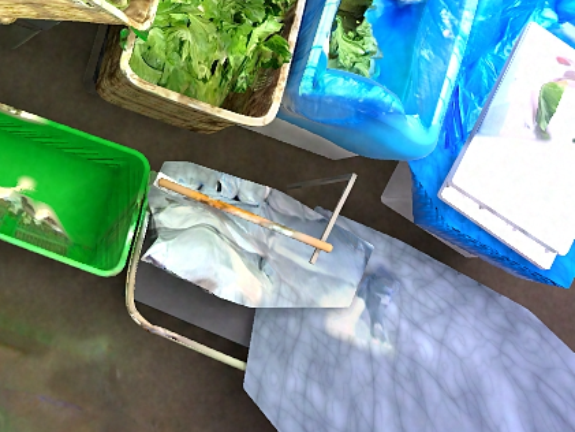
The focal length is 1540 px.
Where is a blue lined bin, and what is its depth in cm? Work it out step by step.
Pixel: (418, 82)
Edges: (301, 16), (461, 60)
Span in the image = √((461 − 301)² + (60 − 16)²) = 166 px
Actual span ≈ 49.5 cm
Distance from the camera = focal length × actual span / span in the image = 1540 × 49.5 / 166 = 459.2 cm
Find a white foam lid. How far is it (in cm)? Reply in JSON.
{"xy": [547, 256], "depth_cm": 462.5}
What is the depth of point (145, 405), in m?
4.823
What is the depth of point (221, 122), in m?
4.509
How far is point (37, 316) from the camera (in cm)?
473.7
